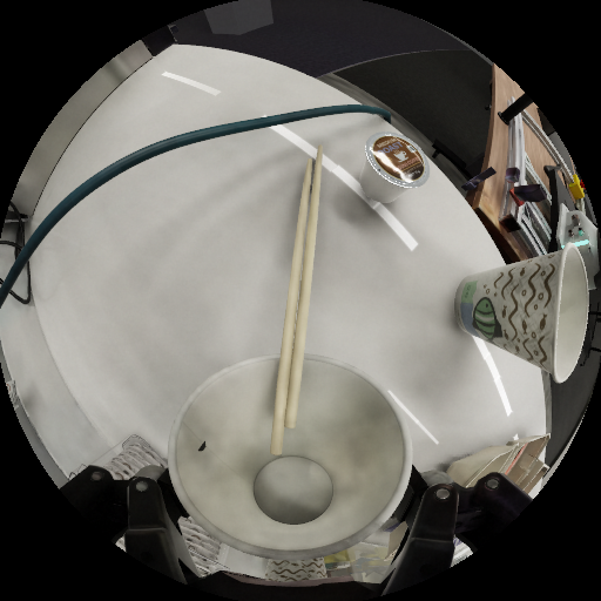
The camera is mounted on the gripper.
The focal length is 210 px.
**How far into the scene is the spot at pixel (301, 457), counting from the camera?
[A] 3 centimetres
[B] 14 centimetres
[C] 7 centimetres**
B

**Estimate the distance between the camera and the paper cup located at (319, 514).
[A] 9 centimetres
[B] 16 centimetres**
A

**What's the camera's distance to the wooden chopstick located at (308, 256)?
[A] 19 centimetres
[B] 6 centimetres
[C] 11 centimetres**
C

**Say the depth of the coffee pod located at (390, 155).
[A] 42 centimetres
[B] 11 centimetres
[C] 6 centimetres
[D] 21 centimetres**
B

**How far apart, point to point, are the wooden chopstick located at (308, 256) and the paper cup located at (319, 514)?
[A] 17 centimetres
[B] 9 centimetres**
A

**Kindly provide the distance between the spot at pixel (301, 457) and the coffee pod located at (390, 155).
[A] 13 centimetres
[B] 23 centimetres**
B

